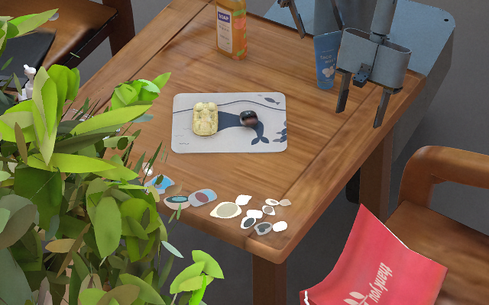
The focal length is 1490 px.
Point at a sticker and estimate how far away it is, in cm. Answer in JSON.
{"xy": [228, 212], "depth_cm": 324.8}
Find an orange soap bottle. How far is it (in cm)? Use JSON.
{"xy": [225, 43], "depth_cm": 362.3}
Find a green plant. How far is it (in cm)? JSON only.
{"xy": [40, 198], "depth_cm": 250.2}
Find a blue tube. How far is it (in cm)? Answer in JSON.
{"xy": [325, 54], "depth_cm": 348.7}
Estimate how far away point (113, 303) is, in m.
2.330
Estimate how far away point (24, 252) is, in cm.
257.0
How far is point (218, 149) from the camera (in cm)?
340.1
